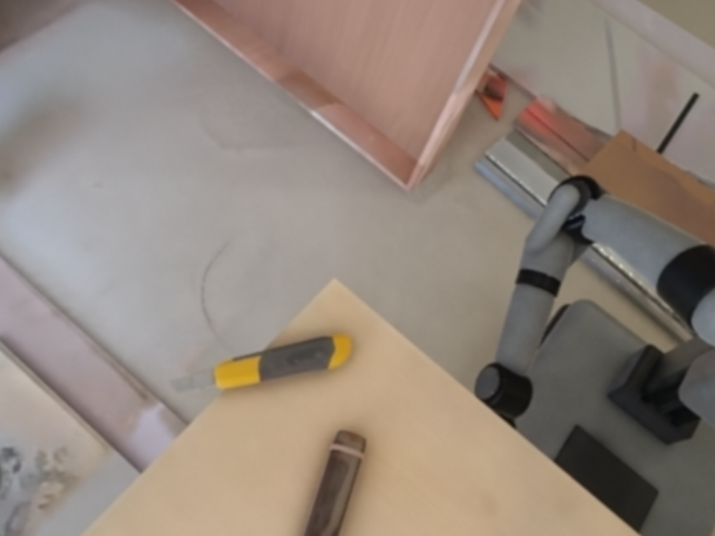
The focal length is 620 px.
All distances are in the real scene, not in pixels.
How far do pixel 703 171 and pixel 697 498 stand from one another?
1053 mm

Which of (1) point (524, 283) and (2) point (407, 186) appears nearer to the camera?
(1) point (524, 283)

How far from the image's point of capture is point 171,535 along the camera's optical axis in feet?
1.865

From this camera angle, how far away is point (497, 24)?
4.151ft

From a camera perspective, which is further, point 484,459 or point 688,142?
point 688,142

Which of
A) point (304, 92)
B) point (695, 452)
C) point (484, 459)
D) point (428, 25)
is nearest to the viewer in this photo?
point (484, 459)

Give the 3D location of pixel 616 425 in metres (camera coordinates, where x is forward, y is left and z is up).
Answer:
(1.285, -0.539, -0.325)

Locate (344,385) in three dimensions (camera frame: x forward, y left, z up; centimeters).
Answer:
(64.2, 1.2, -11.8)

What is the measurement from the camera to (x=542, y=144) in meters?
1.812

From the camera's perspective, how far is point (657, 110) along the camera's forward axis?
194.1cm

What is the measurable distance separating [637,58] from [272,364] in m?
1.938

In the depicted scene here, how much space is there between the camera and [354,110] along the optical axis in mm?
1793

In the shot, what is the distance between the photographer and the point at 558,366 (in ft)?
4.345

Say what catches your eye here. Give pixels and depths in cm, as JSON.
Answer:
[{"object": "utility knife", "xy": [281, 362], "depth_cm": 62.2}]

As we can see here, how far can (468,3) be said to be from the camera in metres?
1.362

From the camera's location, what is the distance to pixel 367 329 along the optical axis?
2.199ft

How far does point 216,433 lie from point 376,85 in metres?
1.276

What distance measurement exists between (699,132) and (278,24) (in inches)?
54.10
